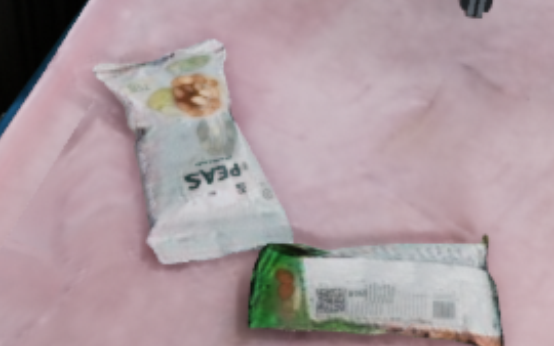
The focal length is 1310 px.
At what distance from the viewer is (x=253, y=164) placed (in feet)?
3.66

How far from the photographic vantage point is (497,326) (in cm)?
105.9

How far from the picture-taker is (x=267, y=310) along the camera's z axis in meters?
1.04

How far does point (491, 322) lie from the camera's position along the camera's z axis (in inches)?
41.77

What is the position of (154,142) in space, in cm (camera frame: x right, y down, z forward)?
(-10.4, -2.6, 112.1)

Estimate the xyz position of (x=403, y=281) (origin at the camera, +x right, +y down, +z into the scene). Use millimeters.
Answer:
(102, 87, 1053)

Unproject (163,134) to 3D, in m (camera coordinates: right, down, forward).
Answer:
(-0.097, -0.033, 1.122)

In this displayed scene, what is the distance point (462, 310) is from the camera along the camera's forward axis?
105.4 cm

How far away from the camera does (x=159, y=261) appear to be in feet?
3.52

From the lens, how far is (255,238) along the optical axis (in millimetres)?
1100

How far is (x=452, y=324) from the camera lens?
1.05 m

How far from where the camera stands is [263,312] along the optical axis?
3.427 feet
